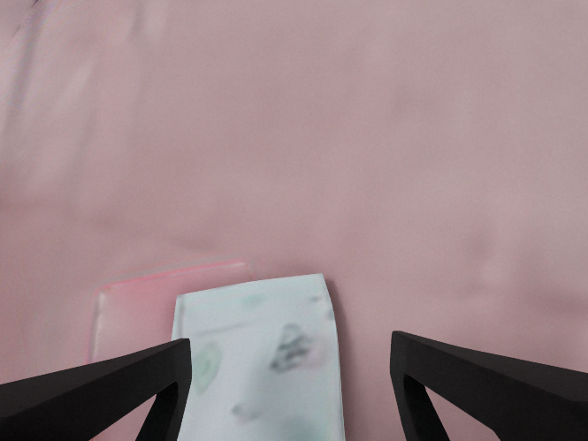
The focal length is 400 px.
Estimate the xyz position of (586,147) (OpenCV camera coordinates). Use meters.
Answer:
(0.169, -0.042, 0.230)

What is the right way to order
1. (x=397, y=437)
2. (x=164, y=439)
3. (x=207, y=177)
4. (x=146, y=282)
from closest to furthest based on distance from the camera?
(x=164, y=439), (x=397, y=437), (x=146, y=282), (x=207, y=177)

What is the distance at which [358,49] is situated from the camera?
0.250 meters

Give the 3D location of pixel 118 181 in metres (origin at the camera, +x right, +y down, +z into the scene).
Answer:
(-0.093, -0.021, 0.211)

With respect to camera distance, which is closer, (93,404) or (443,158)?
(93,404)

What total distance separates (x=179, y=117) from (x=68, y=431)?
19.2 cm

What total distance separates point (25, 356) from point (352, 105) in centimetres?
21.0

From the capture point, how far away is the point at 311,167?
0.716 ft

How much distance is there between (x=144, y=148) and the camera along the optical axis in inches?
8.60

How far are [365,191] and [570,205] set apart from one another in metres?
0.112

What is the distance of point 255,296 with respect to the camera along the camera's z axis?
0.582 feet

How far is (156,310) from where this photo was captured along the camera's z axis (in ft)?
0.615

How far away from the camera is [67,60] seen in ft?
0.781

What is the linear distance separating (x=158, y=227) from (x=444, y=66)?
0.195 m

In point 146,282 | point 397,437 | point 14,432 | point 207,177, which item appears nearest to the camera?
point 14,432

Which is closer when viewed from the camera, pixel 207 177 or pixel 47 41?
pixel 207 177

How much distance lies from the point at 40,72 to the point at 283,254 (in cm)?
18.1

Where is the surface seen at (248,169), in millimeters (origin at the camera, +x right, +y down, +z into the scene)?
(-25, -28, 216)

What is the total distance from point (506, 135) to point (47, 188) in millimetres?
255

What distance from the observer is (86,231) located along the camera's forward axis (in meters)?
0.200

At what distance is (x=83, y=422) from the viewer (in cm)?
6.4

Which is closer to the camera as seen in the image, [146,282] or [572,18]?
[146,282]

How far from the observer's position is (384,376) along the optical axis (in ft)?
0.593
